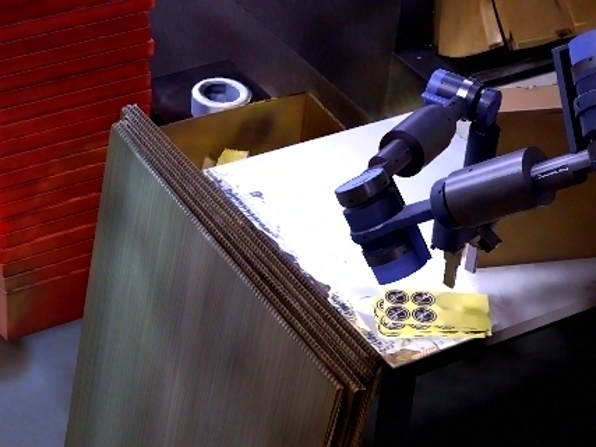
Between the surface at (497, 321) and the surface at (6, 0), what's closest to the camera? surface at (497, 321)
Between the surface at (98, 35) and the sticker sheet near (392, 326), what's closest to the camera? sticker sheet near (392, 326)
Between the surface at (182, 59) and the surface at (108, 220), what's closest to the camera? surface at (108, 220)
Between the flat carton near (251, 235) and the surface at (57, 57), what's closest to the camera? flat carton near (251, 235)
the camera and the surface at (427, 384) more than 600 centimeters apart? no
